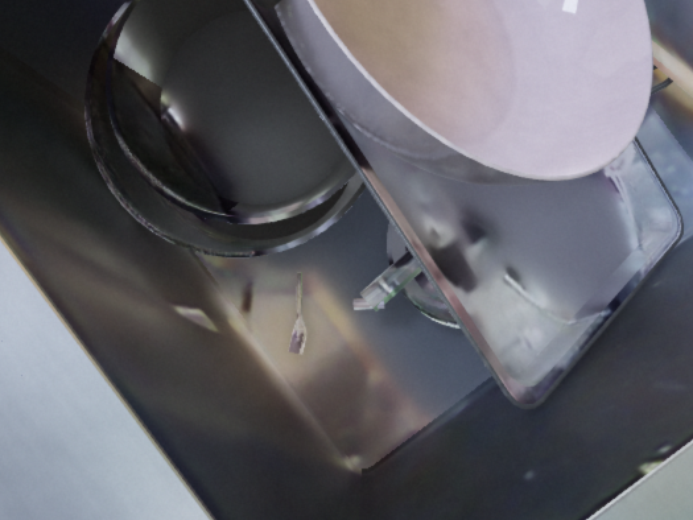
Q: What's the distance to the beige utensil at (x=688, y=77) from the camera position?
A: I'd say 47.2 cm.
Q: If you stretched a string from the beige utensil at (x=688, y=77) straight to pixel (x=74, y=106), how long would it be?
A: I get 51.6 cm.
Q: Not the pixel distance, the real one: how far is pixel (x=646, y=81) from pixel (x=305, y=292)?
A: I get 32.4 cm.
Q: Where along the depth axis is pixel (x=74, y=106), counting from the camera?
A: Pixel (x=74, y=106) sits about 53.9 cm away.
